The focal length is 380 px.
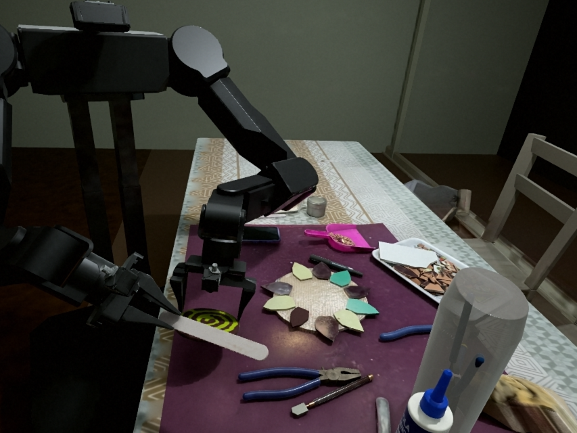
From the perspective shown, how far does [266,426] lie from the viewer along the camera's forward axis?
564mm

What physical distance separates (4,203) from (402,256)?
87.8cm

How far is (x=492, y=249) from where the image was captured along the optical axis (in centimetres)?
174.0

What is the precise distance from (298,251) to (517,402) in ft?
1.845

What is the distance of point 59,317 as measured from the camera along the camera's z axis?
4.593 ft

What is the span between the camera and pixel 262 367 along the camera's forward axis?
0.661 meters

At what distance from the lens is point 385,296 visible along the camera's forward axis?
864 millimetres

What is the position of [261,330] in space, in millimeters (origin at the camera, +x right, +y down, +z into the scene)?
(-53, 222, 738)

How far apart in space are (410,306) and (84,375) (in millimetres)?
1026

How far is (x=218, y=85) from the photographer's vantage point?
0.853 metres

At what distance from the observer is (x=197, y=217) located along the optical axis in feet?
3.705

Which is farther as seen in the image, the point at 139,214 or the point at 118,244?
the point at 118,244

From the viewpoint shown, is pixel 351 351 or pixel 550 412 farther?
pixel 351 351

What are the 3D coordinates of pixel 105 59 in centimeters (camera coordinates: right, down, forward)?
(-36.2, -31.0, 74.7)

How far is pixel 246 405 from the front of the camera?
0.592 m

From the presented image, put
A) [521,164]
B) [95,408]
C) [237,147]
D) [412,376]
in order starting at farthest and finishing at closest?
1. [521,164]
2. [95,408]
3. [237,147]
4. [412,376]

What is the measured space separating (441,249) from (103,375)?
1105 millimetres
